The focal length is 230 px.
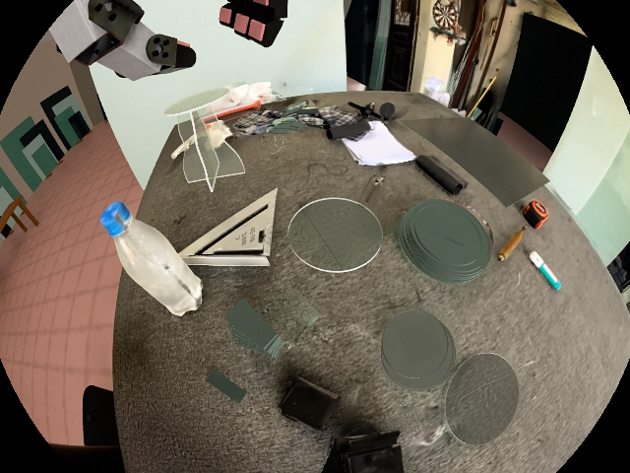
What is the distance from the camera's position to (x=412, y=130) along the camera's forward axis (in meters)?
0.69

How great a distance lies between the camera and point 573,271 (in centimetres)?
32.1

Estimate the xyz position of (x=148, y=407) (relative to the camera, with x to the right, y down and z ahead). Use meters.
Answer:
(-0.250, 0.256, 0.217)

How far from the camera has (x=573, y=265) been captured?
13.01 inches

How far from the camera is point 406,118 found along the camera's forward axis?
2.485ft

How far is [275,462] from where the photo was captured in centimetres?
19.0

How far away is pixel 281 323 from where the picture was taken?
1.034ft

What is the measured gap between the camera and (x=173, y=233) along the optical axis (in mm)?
429

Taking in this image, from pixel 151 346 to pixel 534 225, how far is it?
0.85 meters

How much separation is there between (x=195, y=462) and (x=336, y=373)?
244mm

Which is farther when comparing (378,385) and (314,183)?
(314,183)

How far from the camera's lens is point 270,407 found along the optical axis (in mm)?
240

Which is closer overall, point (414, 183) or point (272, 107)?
point (414, 183)

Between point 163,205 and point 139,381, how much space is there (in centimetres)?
40.3

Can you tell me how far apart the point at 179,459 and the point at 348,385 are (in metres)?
0.27

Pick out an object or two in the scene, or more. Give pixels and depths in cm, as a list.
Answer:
- large dark grey sheet (468, 138): 68.0 cm
- triangular speed square (255, 231): 41.2 cm
- black block (361, 442): 16.3 cm
- small glass disc (422, 350): 26.5 cm
- large round glass disc (342, 231): 41.3 cm
- transparent round-topped stand (203, 129): 43.2 cm

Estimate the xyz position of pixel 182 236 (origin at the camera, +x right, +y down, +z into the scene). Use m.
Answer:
(-0.270, -0.001, 0.423)
